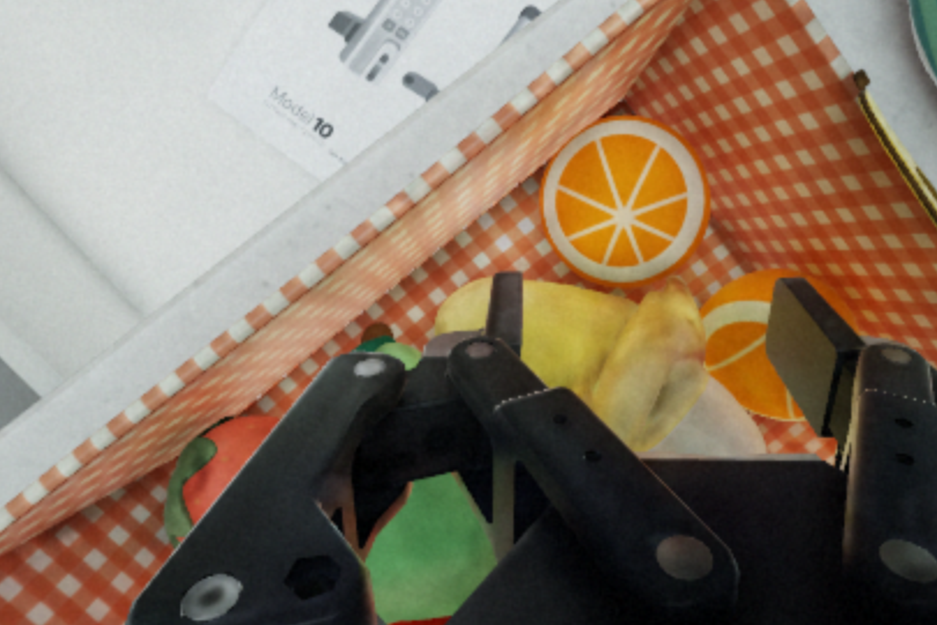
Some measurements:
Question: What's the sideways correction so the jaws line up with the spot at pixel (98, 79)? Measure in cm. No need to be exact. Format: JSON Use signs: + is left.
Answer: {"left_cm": 27}

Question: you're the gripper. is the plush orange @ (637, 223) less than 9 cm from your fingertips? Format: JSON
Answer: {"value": true}

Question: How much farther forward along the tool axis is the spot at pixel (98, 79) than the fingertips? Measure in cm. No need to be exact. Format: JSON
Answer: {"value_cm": 25}

